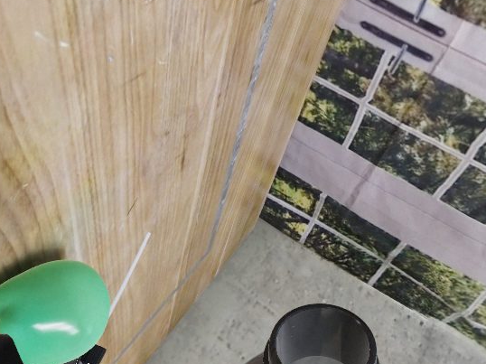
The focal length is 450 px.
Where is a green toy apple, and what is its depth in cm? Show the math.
Pixel: (78, 299)
Endpoints: (23, 271), (68, 361)
Apparent size = √((68 − 23)² + (361 − 271)²) = 101 px
True size ≈ 6.6 cm
Distance = focal length × true size / apparent size = 450 × 6.6 / 101 = 29.4 cm
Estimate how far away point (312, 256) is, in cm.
117.0
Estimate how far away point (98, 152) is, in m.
0.319
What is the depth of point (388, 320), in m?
1.116
